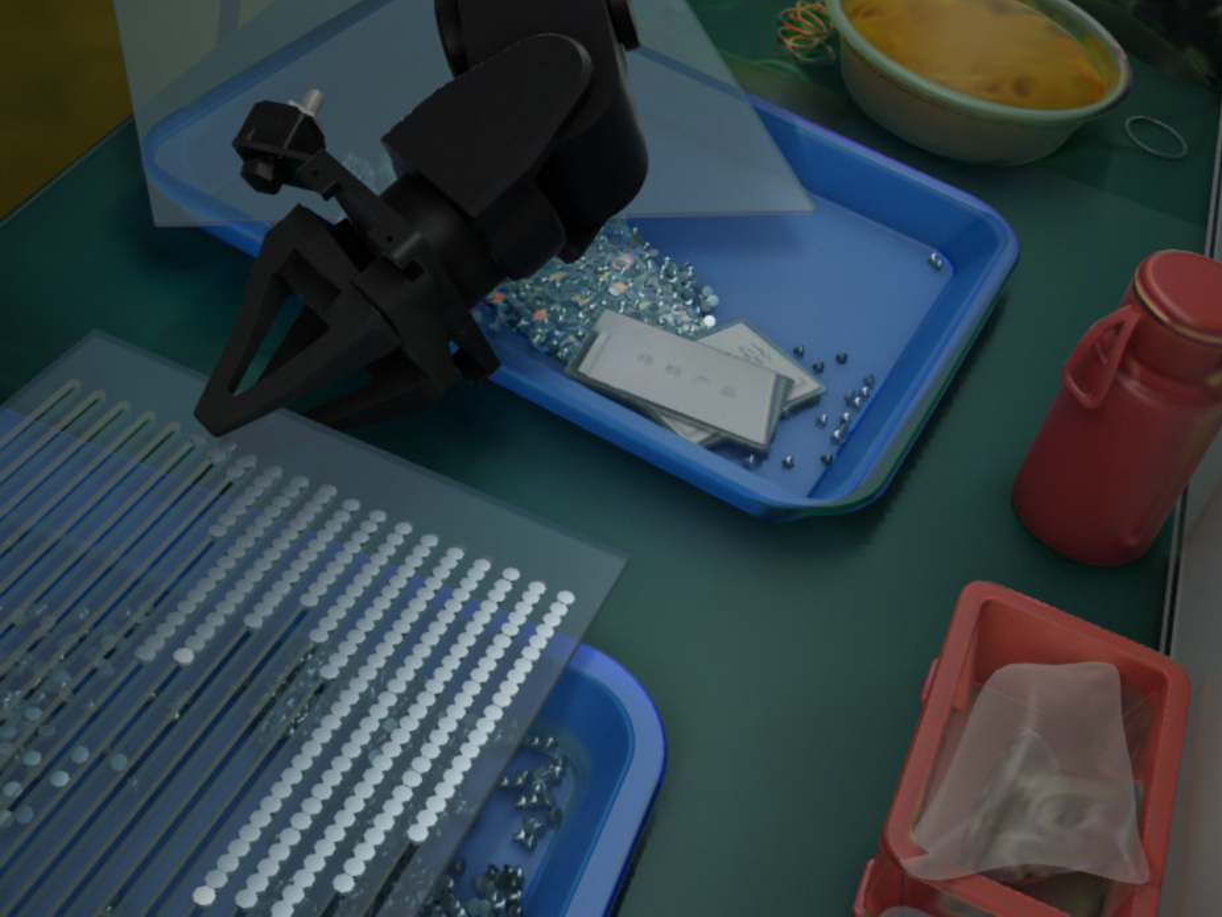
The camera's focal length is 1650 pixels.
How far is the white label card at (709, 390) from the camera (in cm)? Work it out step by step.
True size ≈ 10.0 cm
Edges: (582, 341), (779, 417)
Size in the image = sqrt((779 - 582)^2 + (417 - 341)^2) = 211 px
Depth = focal length * true size / size in the image = 1650 * 10.0 / 211 = 78.2 cm
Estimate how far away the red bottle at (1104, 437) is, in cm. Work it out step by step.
True size ≈ 7.0 cm
Edges: (1050, 405), (1185, 486)
Size in the image = sqrt((1185 - 1050)^2 + (486 - 405)^2) = 157 px
Depth = focal length * true size / size in the image = 1650 * 7.0 / 157 = 73.6 cm
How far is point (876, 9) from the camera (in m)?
1.015
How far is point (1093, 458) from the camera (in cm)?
73.1
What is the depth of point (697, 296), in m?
0.841
